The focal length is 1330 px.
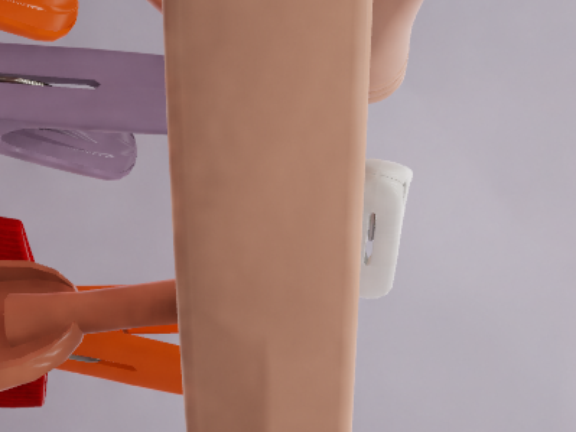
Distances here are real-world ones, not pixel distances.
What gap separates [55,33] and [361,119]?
4.64 inches

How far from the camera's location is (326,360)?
104mm

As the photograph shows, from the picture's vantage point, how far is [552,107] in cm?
54.6

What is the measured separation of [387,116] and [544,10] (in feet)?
0.26

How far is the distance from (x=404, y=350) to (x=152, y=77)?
31.2cm

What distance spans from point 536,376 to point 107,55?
0.34 meters

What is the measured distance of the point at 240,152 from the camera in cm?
9.3

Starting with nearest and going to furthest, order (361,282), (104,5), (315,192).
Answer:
(315,192)
(361,282)
(104,5)

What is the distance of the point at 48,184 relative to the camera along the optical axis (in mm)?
524

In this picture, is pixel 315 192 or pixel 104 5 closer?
pixel 315 192

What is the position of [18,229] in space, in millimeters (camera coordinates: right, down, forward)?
(-60, 3, 302)

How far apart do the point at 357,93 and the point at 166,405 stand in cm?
44.1

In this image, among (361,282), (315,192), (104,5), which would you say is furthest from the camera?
(104,5)

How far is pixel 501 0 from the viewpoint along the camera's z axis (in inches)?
21.56

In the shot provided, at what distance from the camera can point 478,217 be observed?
539 mm

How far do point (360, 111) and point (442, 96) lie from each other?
456mm

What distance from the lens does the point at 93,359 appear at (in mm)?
315

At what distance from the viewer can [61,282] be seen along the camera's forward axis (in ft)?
0.39

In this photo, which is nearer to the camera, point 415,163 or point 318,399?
point 318,399

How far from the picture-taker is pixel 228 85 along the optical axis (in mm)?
91

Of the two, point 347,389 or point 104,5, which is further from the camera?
point 104,5

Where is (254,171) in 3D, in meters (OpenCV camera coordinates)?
(-0.002, -0.003, 0.094)

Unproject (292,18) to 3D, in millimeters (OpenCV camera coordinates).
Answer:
(0, -13, 88)
